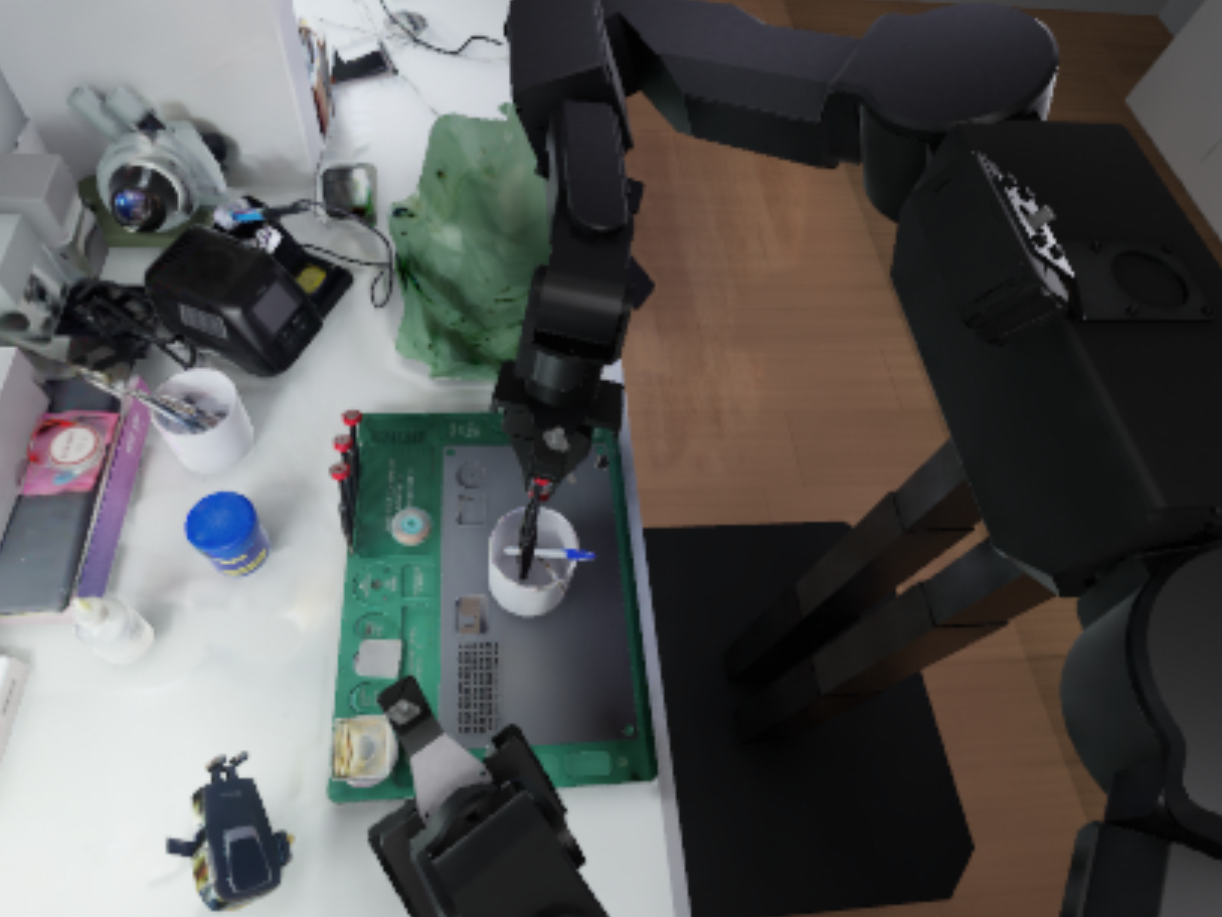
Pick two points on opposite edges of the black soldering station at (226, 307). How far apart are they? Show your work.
True span ≈ 17.9 cm
Edges: (194, 349), (286, 232)
Span in pixels = sqrt((286 - 194)^2 + (349 - 232)^2) = 149 px
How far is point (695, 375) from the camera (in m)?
1.931
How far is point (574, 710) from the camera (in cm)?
74.9
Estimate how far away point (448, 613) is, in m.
0.785
